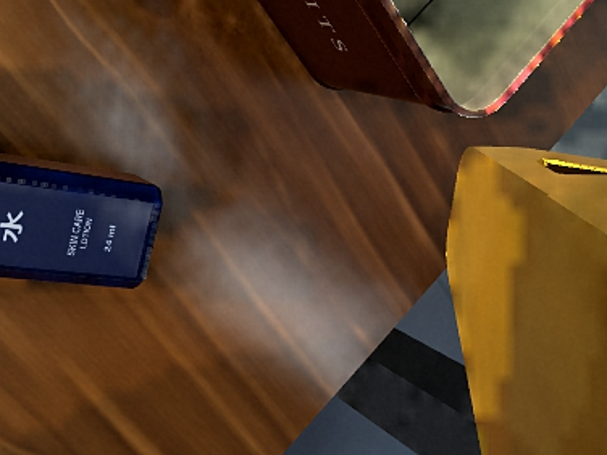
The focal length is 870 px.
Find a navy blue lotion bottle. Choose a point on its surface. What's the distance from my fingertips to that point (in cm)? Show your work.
Where the fingertips would meet: at (181, 186), depth ~ 8.6 cm
Navy blue lotion bottle: at (73, 225), depth ~ 21.2 cm
Ahead = object depth - fingertip depth = 21.2 - 8.6 = 12.6 cm
Right of the fingertips ~ -2.8 cm
Down from the fingertips ~ 1.9 cm
Total distance = sqrt(ahead**2 + right**2 + down**2) = sqrt(12.6**2 + (-2.8)**2 + 1.9**2) = 13.0 cm
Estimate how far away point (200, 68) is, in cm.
24.6
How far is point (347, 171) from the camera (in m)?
0.28
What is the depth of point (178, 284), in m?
0.25
